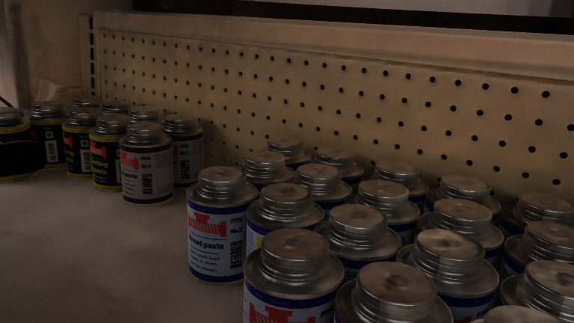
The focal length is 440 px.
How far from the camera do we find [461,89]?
17.03 inches

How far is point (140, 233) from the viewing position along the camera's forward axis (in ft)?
1.618

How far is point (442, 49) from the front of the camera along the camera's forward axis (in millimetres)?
432

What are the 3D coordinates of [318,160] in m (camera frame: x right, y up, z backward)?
(0.035, 0.001, -0.479)

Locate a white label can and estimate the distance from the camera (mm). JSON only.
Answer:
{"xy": [152, 146], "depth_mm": 544}

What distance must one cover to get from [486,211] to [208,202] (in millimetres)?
231

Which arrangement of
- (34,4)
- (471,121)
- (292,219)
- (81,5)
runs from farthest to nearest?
(81,5), (34,4), (471,121), (292,219)

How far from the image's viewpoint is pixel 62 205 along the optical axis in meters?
0.556

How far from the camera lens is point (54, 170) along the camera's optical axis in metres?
0.673

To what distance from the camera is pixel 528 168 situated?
1.353ft

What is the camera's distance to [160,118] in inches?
27.48

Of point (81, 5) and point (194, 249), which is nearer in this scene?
point (194, 249)

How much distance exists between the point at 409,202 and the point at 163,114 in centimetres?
44.8

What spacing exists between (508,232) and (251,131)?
345 mm

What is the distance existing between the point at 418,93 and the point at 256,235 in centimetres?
23.2

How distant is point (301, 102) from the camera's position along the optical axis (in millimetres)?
544

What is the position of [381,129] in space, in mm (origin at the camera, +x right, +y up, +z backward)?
(105, 35, -490)

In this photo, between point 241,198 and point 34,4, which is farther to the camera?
point 34,4
